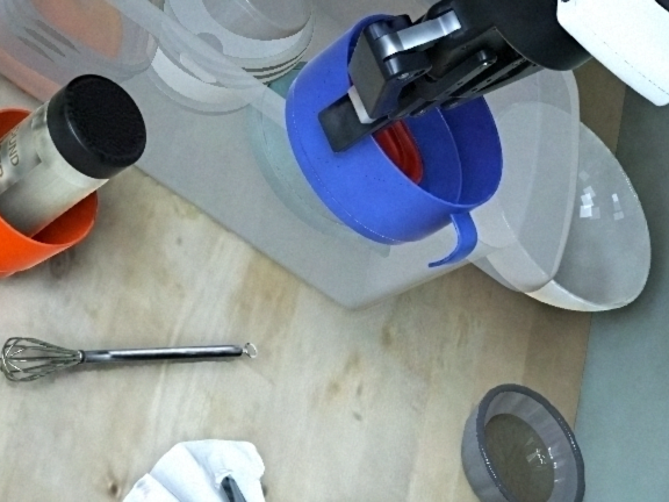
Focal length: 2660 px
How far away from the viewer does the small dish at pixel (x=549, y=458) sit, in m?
~1.5 m.
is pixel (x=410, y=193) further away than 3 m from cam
No.
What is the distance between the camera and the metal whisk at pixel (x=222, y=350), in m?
~1.4 m.
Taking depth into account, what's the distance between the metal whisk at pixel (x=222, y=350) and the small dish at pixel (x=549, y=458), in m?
~0.2 m.
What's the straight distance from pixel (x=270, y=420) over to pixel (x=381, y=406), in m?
~0.1 m.
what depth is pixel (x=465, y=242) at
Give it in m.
~1.3 m.
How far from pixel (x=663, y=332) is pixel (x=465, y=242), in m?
~0.3 m.
